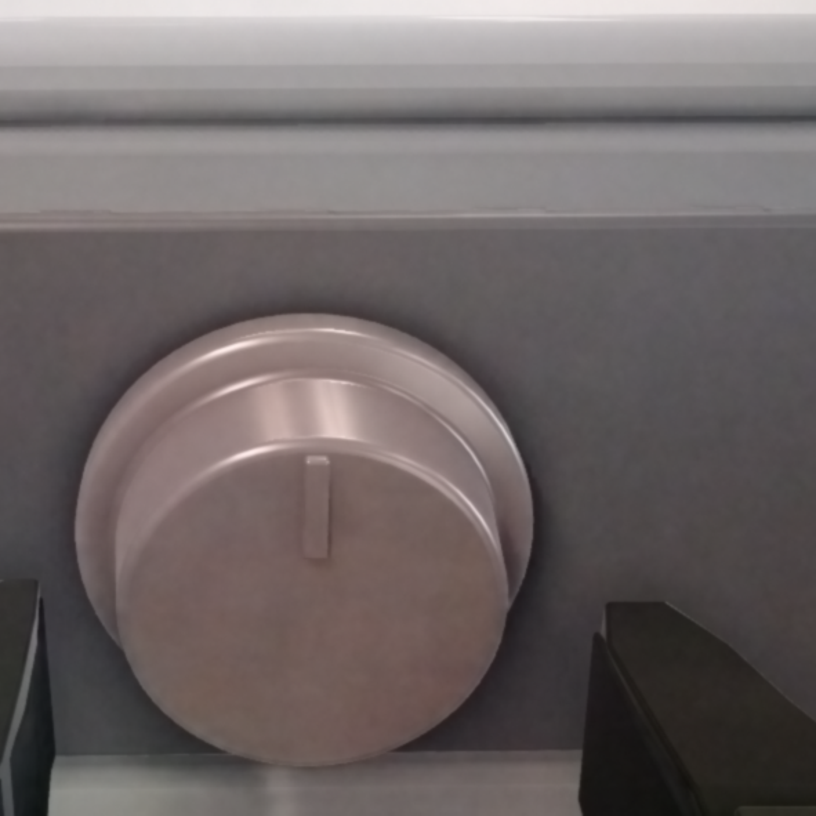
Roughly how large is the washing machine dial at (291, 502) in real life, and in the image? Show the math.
Real size ≈ 4.6 cm
Edges: (190, 342), (432, 727)
Size in the image = sqrt((432 - 190)^2 + (727 - 342)^2) = 455 px
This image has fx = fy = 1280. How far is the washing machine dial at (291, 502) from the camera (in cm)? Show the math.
Depth = focal length * real size / size in the image = 1280 * 4.6 / 455 = 12.9 cm
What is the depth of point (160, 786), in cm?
15.9
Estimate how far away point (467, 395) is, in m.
0.13
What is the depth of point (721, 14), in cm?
12.8
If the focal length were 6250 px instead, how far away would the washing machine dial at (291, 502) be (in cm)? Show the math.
Depth = focal length * real size / size in the image = 6250 * 4.6 / 455 = 63.2 cm
